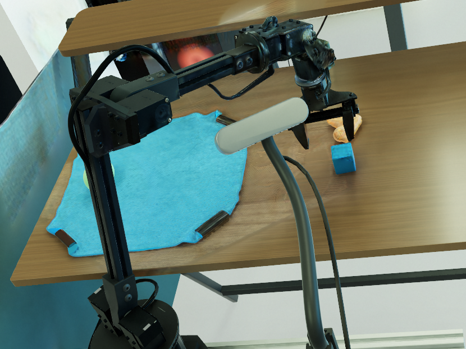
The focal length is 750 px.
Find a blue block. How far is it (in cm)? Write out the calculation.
Location: (343, 152)
Edge pixels: (340, 144), (345, 172)
Apparent size = sqrt((345 - 340)**2 + (172 - 144)**2) = 28 px
Physical size ~ 4.0 cm
Distance = focal length * physical size / apparent size = 750 * 4.0 / 28 = 107.1 cm
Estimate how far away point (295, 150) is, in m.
1.106
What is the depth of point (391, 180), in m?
1.010
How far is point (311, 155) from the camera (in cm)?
108.8
